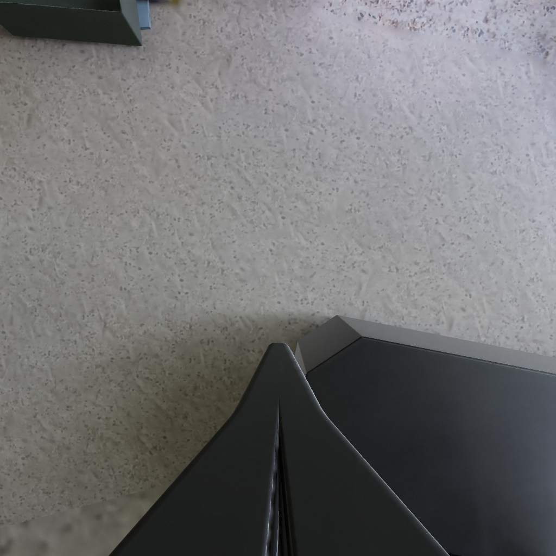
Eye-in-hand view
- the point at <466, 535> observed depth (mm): 502
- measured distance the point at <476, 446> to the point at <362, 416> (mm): 156
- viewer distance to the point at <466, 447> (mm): 498
